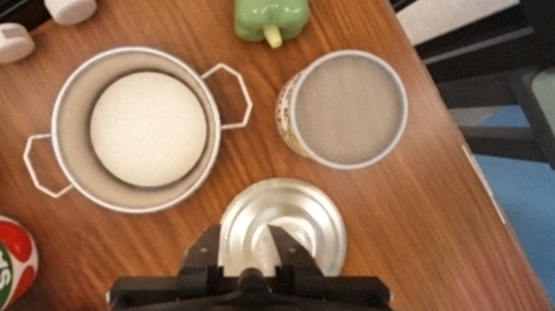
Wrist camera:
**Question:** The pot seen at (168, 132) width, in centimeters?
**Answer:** 9.9 cm

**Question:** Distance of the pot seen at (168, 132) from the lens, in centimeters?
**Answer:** 22.6 cm

